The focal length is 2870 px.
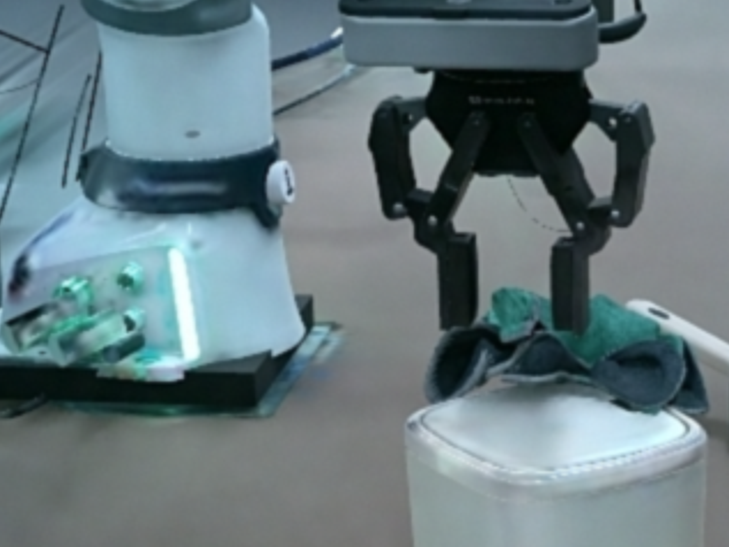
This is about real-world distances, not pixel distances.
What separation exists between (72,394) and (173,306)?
90 millimetres

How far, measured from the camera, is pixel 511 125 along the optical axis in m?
1.418

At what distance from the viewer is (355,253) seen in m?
2.225

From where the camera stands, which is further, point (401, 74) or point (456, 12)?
point (401, 74)

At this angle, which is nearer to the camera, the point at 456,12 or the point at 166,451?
the point at 456,12

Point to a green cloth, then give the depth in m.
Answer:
(610, 357), 1.495 m

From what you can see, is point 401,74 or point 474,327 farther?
point 401,74

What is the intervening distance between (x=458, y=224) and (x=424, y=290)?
7.13 inches

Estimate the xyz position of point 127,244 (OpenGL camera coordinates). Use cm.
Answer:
(-15.5, 1.9, -188.0)

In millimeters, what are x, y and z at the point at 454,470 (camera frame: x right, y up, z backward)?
(44, -97, -1413)

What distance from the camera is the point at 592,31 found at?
131.6 centimetres

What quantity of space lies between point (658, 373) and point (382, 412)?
414 mm

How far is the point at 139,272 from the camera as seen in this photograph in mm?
1877

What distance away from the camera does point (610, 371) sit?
1483 millimetres

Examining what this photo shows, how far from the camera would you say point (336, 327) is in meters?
2.047

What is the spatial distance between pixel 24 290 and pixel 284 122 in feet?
2.503

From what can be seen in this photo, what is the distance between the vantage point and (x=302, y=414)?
6.139ft

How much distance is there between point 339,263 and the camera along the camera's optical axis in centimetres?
220.3
